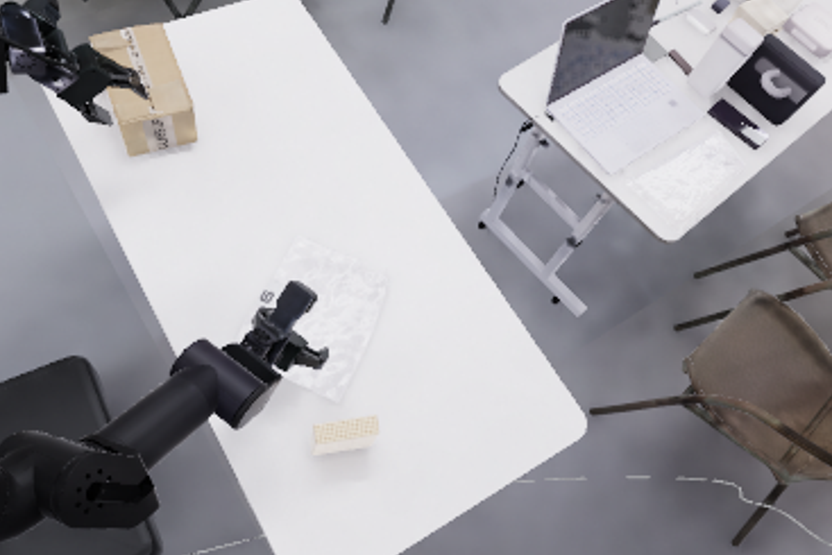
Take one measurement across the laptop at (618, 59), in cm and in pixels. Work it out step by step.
True span: about 38.2 cm
Edge pixels: (592, 7), (661, 144)
Apparent span = sqrt((661 - 592)^2 + (144 - 7)^2) = 153 px
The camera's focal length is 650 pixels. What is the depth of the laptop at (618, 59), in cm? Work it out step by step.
Depth = focal length * true span / apparent span = 650 * 38.2 / 153 = 162.3 cm
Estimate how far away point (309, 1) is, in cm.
260.0
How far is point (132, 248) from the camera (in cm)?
119.6
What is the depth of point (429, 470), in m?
1.111
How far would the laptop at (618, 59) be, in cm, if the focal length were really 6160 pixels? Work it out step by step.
Depth = focal length * true span / apparent span = 6160 * 38.2 / 153 = 1538.0 cm
